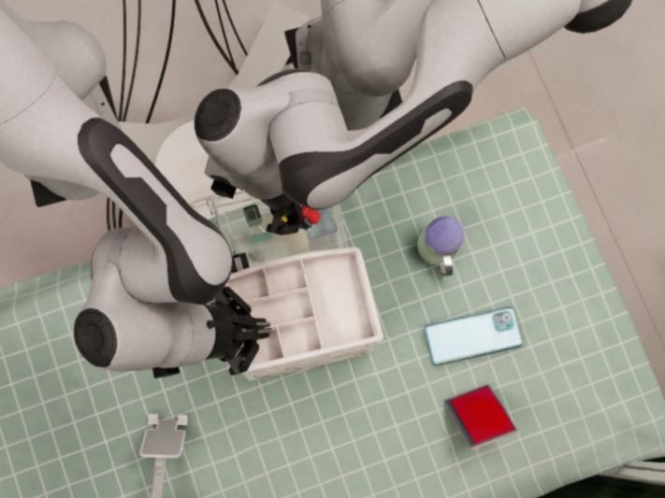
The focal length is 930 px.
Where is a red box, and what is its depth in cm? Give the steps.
Pixel: (497, 443)
Endpoints: (470, 389), (499, 462)
Size in the image = √((499 - 470)² + (462 - 389)²) = 79 px
Physical size ≈ 13.1 cm
Distance = focal length × physical size / size in the image = 930 × 13.1 / 79 = 154.2 cm
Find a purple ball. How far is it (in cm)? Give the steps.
Pixel: (446, 242)
Endpoints: (425, 234), (463, 234)
Size in the image = 463 - 425 = 38 px
Physical size ≈ 6.3 cm
Distance = focal length × physical size / size in the image = 930 × 6.3 / 38 = 154.2 cm
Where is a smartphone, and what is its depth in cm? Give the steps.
Pixel: (453, 340)
Endpoints: (427, 346), (518, 326)
Size in the image = √((518 - 427)² + (346 - 326)²) = 93 px
Physical size ≈ 16.4 cm
Distance = focal length × physical size / size in the image = 930 × 16.4 / 93 = 164.0 cm
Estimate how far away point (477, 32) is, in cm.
107.2
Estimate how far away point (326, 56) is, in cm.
146.6
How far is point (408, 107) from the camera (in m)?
1.095
